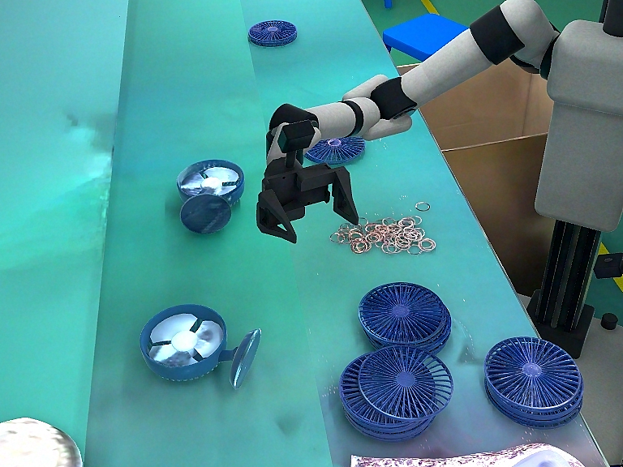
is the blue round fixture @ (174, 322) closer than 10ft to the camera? Yep.
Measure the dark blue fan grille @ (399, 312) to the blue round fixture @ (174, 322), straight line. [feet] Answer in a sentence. That's roughly 1.3ft.
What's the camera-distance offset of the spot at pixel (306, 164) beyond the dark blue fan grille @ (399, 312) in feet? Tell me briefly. About 1.5ft.
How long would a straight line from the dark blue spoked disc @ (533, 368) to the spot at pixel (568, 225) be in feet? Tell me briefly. Roughly 2.1ft in a straight line.
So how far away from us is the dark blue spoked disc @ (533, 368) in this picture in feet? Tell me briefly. Around 3.8ft.
